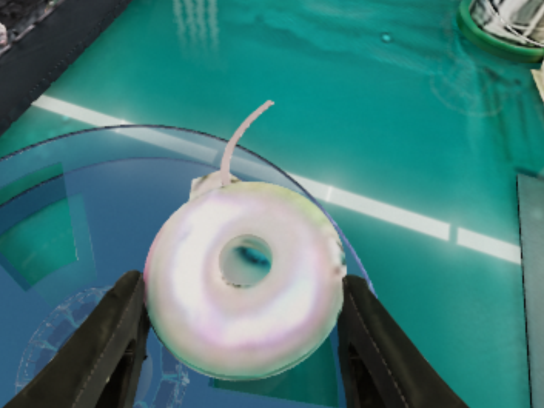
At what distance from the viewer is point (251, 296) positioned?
0.318ft

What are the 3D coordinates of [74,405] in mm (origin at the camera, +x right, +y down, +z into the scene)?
(-30, 29, 63)

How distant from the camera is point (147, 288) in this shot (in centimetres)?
9.9

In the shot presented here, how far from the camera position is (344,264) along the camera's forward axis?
10.5cm

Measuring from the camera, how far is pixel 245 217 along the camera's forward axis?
4.22 inches

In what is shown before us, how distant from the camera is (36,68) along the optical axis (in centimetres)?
18.3

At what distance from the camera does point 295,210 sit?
0.358ft

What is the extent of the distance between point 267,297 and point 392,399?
0.109 ft

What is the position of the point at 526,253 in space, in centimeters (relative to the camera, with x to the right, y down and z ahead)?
(10.2, 1.7, 17.4)

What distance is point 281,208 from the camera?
0.358 ft

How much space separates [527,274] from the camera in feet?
0.559

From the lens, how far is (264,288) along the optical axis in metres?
0.098

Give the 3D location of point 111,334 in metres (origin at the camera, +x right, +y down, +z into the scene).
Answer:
(-0.031, 0.023, 0.077)
